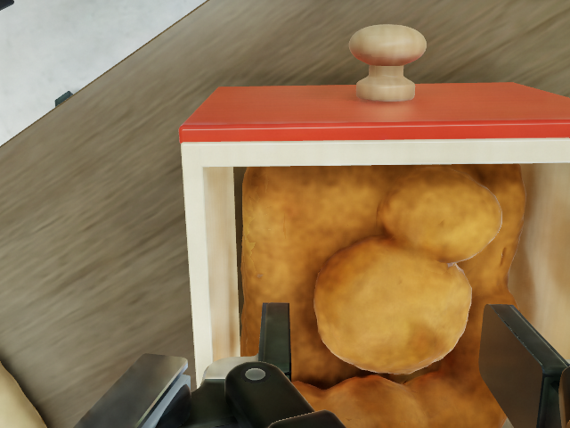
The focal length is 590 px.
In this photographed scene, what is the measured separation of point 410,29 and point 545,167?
0.062m

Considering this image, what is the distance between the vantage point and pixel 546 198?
0.184 meters

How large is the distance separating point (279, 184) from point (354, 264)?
0.034m

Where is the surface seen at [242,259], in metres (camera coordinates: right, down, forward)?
(-0.015, 0.017, 0.212)

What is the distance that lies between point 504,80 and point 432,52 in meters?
0.032

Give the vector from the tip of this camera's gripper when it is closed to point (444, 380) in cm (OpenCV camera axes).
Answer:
(2.6, 2.3, 2.9)

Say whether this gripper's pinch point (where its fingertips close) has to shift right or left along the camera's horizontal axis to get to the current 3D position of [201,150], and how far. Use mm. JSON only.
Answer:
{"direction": "left", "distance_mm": 48}

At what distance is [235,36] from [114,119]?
0.196ft

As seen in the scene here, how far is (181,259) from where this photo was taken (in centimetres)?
25.9

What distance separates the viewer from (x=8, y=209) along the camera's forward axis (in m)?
0.252

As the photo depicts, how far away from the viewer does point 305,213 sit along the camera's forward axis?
0.184 metres

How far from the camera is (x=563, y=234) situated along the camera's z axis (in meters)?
0.173

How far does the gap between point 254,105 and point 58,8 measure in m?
0.850

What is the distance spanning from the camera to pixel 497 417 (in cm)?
19.2

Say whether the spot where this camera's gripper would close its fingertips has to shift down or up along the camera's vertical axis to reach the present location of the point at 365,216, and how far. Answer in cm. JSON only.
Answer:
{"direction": "up", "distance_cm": 3.2}

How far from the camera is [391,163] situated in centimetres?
14.5

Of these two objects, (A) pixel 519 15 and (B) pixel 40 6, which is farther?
(B) pixel 40 6

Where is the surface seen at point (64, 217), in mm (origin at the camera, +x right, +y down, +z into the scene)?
(-95, 1, 253)

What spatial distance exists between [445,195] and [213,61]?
112mm

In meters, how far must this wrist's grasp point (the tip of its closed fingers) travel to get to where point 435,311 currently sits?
0.018

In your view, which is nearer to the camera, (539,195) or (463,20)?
(539,195)

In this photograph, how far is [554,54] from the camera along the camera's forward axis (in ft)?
0.759

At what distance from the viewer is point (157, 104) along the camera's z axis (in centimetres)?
23.7

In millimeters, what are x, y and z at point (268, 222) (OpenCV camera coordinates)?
(-5, 3, 186)

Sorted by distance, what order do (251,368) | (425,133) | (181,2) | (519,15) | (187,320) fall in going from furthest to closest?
(181,2) > (187,320) > (519,15) > (425,133) > (251,368)

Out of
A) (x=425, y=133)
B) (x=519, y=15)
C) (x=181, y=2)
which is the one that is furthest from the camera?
(x=181, y=2)

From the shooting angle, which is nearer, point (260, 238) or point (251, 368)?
point (251, 368)
